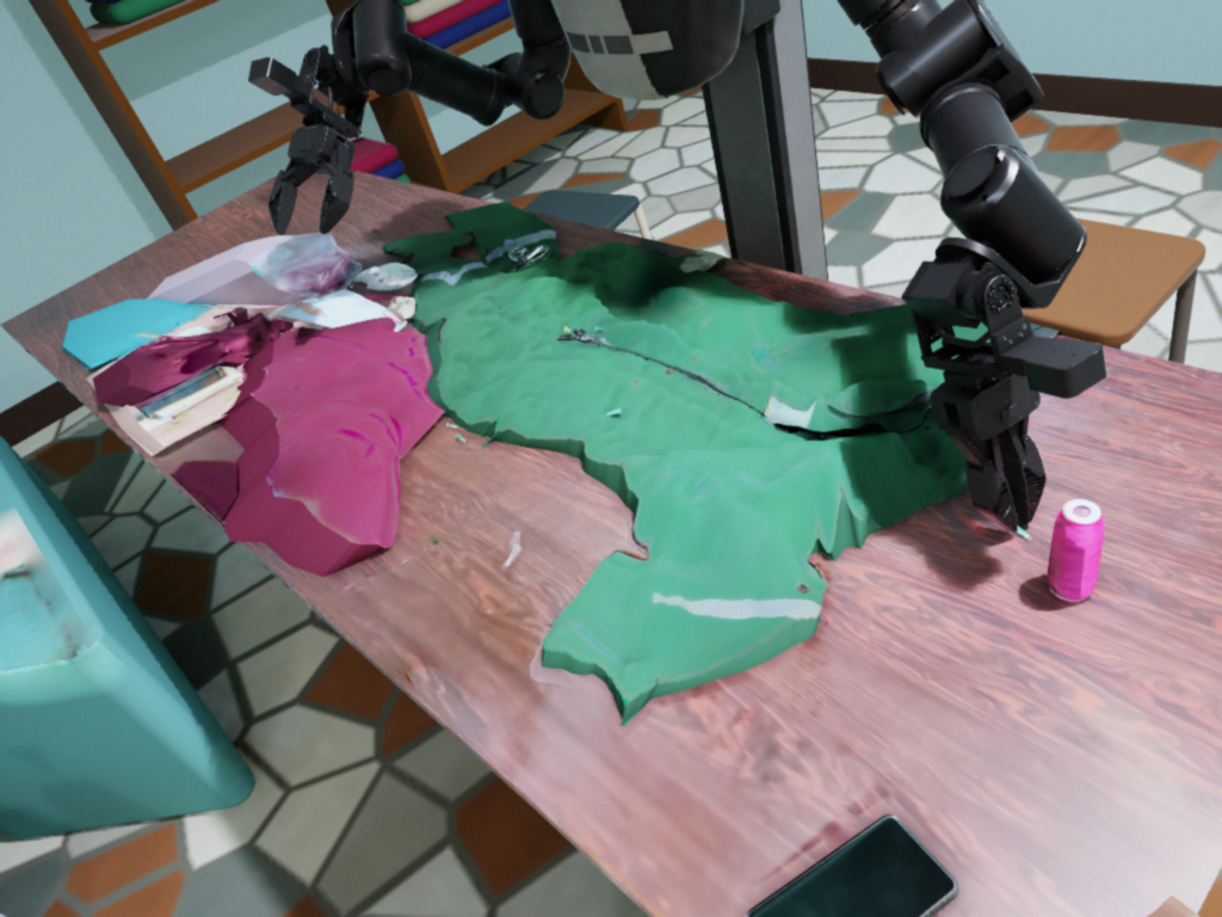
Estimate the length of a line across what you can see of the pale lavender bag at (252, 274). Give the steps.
Actual size ~ 12.8 cm
Opposite edges: (246, 242), (259, 305)
Size in pixels = sqrt((259 - 246)**2 + (305 - 242)**2) = 64 px
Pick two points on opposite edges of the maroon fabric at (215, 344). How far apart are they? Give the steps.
Actual size ~ 36.8 cm
Opposite edges: (95, 389), (283, 320)
Size in pixels = sqrt((283 - 95)**2 + (389 - 320)**2) = 200 px
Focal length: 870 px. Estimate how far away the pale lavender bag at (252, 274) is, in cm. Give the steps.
Distance from the camera = focal length * actual size / size in pixels = 870 * 12.8 / 64 = 174.0 cm
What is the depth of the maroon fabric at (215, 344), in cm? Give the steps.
Distance from the camera = focal length * actual size / size in pixels = 870 * 36.8 / 200 = 160.1 cm
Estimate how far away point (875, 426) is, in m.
1.005
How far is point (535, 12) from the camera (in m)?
1.308
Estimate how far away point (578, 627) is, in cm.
92.2
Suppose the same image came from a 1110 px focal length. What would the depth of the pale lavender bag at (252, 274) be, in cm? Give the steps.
Distance from the camera = focal length * actual size / size in pixels = 1110 * 12.8 / 64 = 222.0 cm
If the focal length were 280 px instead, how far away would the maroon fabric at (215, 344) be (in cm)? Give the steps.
Distance from the camera = focal length * actual size / size in pixels = 280 * 36.8 / 200 = 51.5 cm
